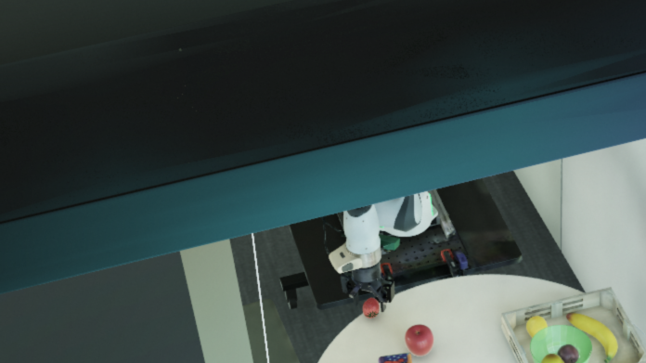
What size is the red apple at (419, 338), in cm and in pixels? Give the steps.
Actual size: about 8.2 cm
Edge pixels: (419, 324), (419, 356)
Size in the image = 356 - 324 = 32 px
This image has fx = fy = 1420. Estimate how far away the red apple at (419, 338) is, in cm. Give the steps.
Depth = focal length * actual size / size in the image = 1420 * 8.2 / 32 = 363.9 cm
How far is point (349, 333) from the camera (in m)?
3.738
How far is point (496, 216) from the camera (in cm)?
413.5
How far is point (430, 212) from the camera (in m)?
4.038
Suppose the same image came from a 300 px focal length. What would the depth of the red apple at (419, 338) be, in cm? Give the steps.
Depth = focal length * actual size / size in the image = 300 * 8.2 / 32 = 76.9 cm
